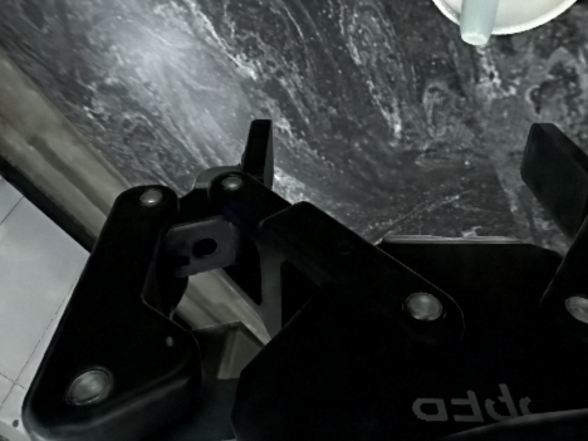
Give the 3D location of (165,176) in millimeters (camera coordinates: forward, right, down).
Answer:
(515, -139, -54)

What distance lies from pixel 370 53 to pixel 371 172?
0.443 ft

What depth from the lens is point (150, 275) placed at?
0.312 feet

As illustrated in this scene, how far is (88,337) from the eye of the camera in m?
0.080

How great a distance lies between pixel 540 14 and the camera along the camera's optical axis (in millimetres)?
230

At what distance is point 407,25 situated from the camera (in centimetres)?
34.5

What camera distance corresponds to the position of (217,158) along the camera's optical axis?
0.484 meters

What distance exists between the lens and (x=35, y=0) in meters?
0.375

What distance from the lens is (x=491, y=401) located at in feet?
0.237

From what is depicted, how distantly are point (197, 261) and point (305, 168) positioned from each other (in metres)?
0.367

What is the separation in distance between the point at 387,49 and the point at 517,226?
25.3 cm

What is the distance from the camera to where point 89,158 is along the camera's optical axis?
1915mm

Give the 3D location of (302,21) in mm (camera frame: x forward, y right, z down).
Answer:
(356, 7, -163)

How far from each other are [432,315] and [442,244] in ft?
0.094

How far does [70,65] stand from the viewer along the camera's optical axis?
42.1cm

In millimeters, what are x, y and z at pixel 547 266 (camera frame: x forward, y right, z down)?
(93, 50, 8)
